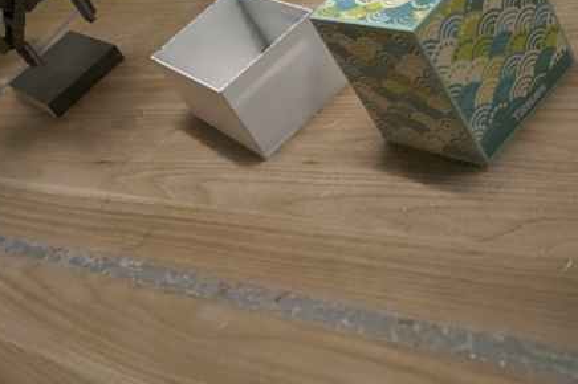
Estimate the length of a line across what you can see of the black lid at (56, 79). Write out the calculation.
True span ≈ 11.9 cm
Edges: (31, 103), (100, 40)
Span in pixels = √((100 − 31)² + (103 − 40)²) = 93 px
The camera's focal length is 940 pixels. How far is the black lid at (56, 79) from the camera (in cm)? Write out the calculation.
Depth = focal length × true span / span in pixels = 940 × 11.9 / 93 = 120.3 cm
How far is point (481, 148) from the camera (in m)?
0.656
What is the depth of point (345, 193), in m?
0.731
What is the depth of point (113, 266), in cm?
83.4
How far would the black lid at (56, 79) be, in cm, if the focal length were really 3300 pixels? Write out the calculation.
Depth = focal length × true span / span in pixels = 3300 × 11.9 / 93 = 422.3 cm
